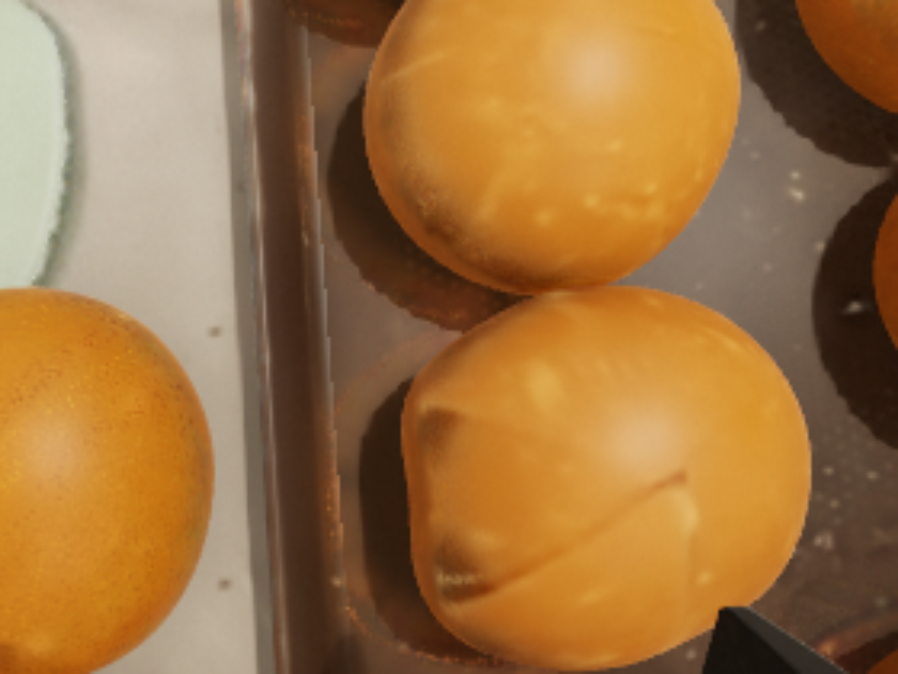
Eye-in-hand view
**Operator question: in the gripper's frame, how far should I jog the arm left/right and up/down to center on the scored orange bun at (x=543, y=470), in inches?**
right: 1.6 / down: 0.8

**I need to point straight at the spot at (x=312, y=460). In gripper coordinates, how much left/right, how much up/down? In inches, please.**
left: 0.5 / down: 2.0

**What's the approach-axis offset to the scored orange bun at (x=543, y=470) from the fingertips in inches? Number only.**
2.5

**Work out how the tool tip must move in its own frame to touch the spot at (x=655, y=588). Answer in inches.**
right: 2.5 / down: 1.6 / forward: 2.0

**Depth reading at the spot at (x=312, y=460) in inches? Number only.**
8.4

